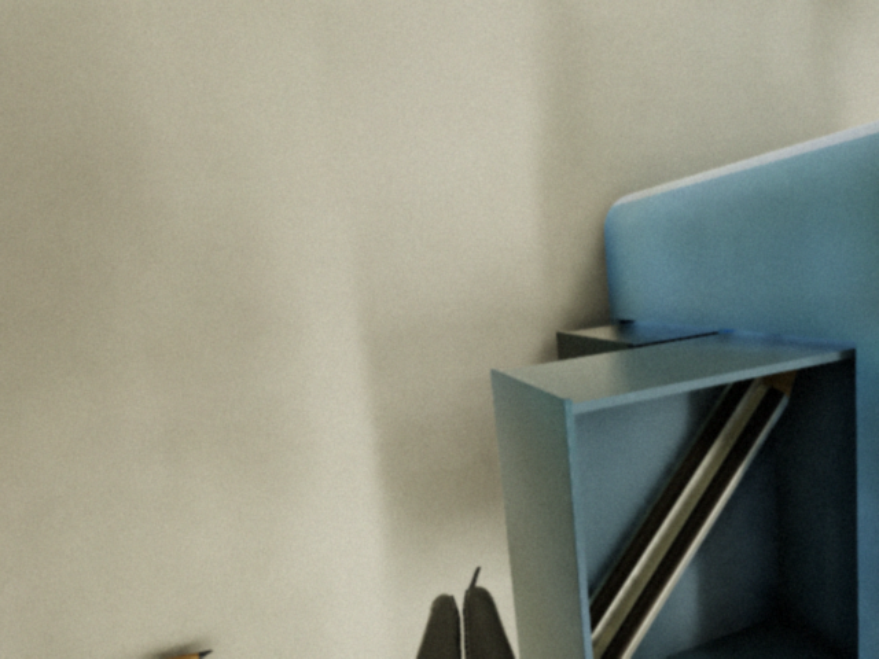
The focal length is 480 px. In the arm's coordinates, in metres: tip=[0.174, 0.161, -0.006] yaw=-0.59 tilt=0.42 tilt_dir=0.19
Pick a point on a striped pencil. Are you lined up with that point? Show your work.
Striped pencil: pixel (647, 585)
Where the gripper would land: (387, 459)
Error right in the picture ≈ 0.058 m
Error up in the picture ≈ -0.019 m
Picture right, in the arm's axes = (cos(yaw), sin(yaw)) = (cos(-0.59), sin(-0.59)) = (0.831, -0.556)
Picture up, in the arm's axes = (-sin(yaw), cos(yaw)) = (0.556, 0.831)
Move = error right × picture right + error up × picture up = 0.058 × (0.831, -0.556) + (-0.019) × (0.556, 0.831) = (0.038, -0.048) m
Target = tip + move = (0.174, 0.161) + (0.038, -0.048) = (0.212, 0.113) m
Distance to move = √(0.038² + (-0.048)²) = 0.061 m
Lined up (within 0.02 m)? 0.061 ≥ 0.02, so no
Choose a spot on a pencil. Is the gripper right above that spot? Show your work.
Pencil: pixel (683, 471)
Where the gripper would land: (387, 459)
Error right in the picture ≈ 0.076 m
Error up in the picture ≈ 0.007 m (measured parallel to the ground, though from here the point appears below the landing spot)
Picture right, in the arm's axes = (cos(yaw), sin(yaw)) = (cos(-0.59), sin(-0.59)) = (0.831, -0.556)
Picture up, in the arm's axes = (-sin(yaw), cos(yaw)) = (0.556, 0.831)
Move = error right × picture right + error up × picture up = 0.076 × (0.831, -0.556) + 0.007 × (0.556, 0.831) = (0.067, -0.036) m
Target = tip + move = (0.174, 0.161) + (0.067, -0.036) = (0.241, 0.125) m
Distance to move = √(0.067² + (-0.036)²) = 0.076 m
Lined up (within 0.02 m)? 0.076 ≥ 0.02, so no
